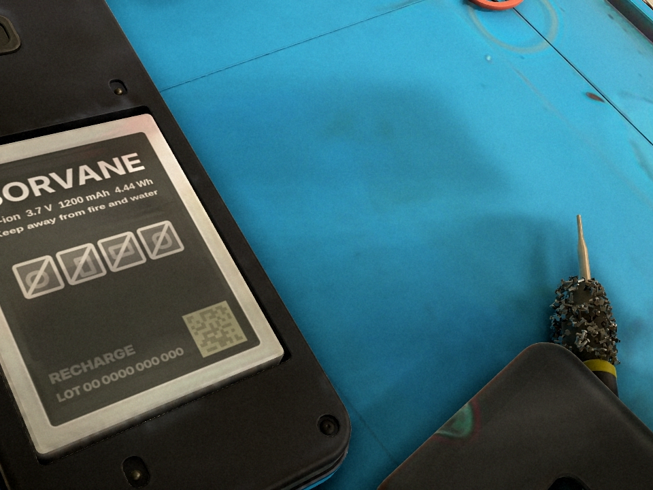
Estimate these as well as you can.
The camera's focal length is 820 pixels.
2.9 inches — is the screwdriver located at (598, 335) closer than that to the camera?

No.

From this vantage point, how far off is pixel (35, 19)?

About 6.4 inches.

Estimate the real-world distance between pixel (35, 19) and the screwdriver located at (598, 335).

Estimated: 5.0 inches.

